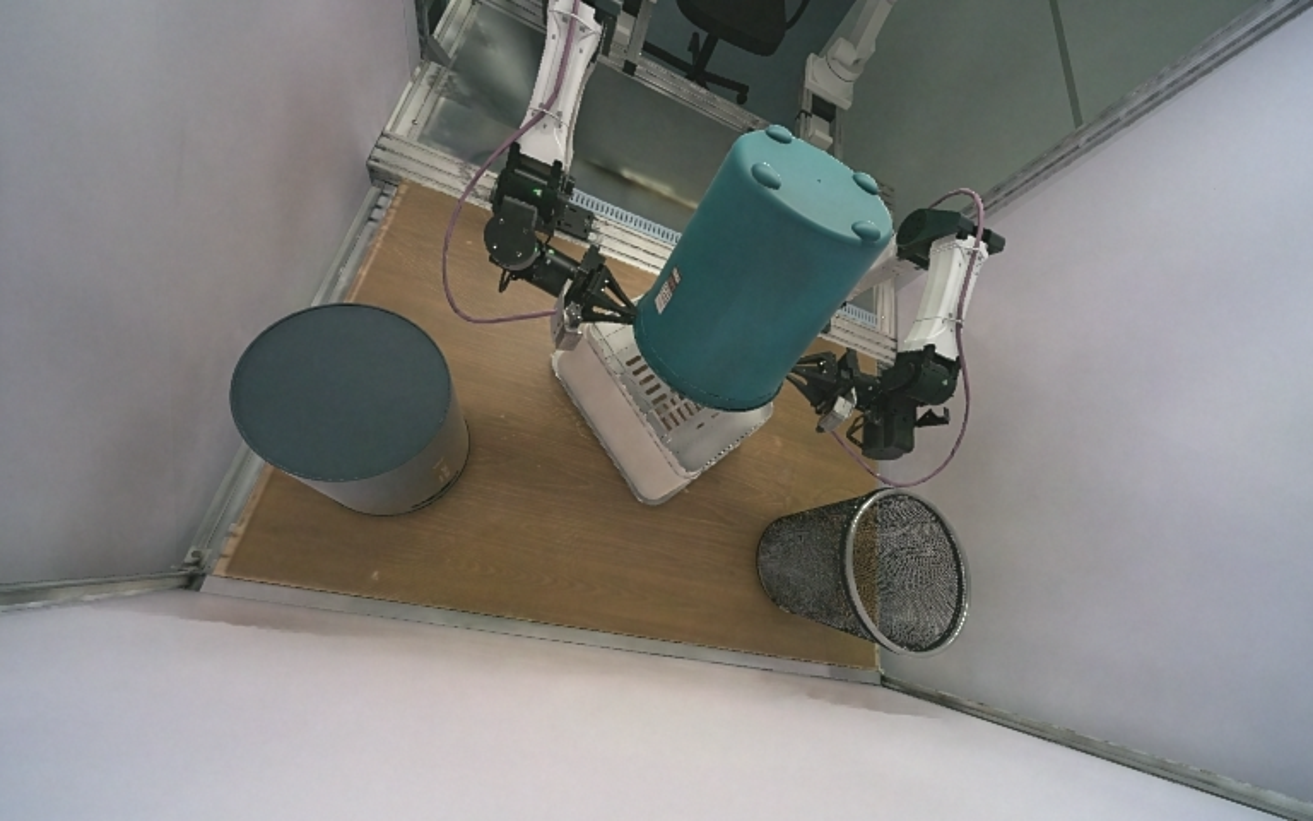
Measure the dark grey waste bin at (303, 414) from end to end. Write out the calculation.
Real span ~ 29.9 cm
Edge pixels: (253, 341), (466, 465)
Span in pixels = sqrt((466 - 253)**2 + (465 - 341)**2) = 246 px
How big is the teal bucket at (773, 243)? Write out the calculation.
Real span ~ 32.6 cm
Edge pixels: (687, 398), (833, 157)
Span in pixels = sqrt((833 - 687)**2 + (398 - 157)**2) = 282 px
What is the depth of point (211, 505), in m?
0.66
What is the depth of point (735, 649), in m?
0.83
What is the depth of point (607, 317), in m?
0.64
